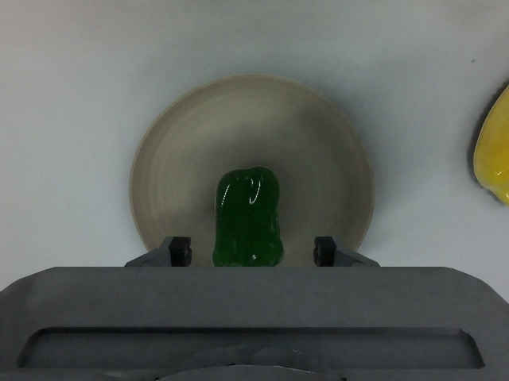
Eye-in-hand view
Query: The gripper should point straight at the surface at x=406, y=11. How far must it move in each in-plane direction?
Result: Right 12.9 cm, up 15.7 cm
Query: Which way, and how far, should the hand shift sideways to be centered on the surface at x=21, y=220?
Result: Left 24.4 cm
Query: Along the tool's pointing axis, how far past the tip is the green pepper?
Result: 5.4 cm
Query: The gripper should point straight at the surface at x=403, y=12. How far must it move in each in-plane direction?
Result: Right 12.6 cm, up 15.6 cm
Query: How far ahead of your fingertips is the surface at x=21, y=220, counting only the way the gripper faces?
Result: 11.6 cm
Query: What depth does the camera see the surface at x=403, y=12 at?
Result: 24.6 cm
Query: With a tolerance of 3 cm, is the gripper pointed at the green pepper? (Y/N)
Result: Y
Query: Report the distance the surface at x=406, y=11 lies ahead of the fingertips along the gripper's heading.
Result: 11.5 cm
